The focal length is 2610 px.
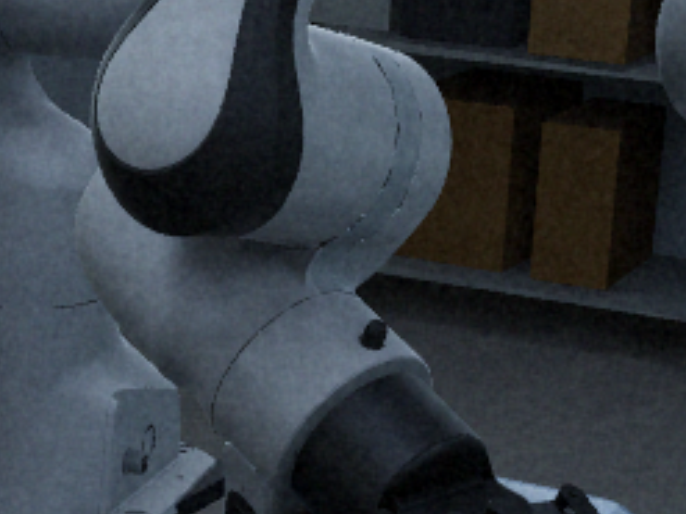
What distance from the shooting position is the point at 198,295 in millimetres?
1147

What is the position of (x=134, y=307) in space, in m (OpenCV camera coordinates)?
(-0.093, 0.022, 1.168)

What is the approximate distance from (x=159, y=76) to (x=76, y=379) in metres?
0.47

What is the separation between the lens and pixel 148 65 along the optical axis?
3.488 ft

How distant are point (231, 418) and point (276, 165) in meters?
0.13

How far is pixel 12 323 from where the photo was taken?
147.7 centimetres

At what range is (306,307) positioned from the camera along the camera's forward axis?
1.13 m

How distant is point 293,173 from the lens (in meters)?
1.07

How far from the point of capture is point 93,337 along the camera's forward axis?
1.51 m

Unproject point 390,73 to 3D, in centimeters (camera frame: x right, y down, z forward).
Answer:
(2.0, -7.9, 113.8)

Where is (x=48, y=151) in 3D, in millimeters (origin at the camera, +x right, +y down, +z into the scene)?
(-166, -60, 1468)

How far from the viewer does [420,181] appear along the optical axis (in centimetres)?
114.7

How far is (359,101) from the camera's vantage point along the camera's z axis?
43.50 inches

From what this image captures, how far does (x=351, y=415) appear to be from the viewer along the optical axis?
1.10 metres
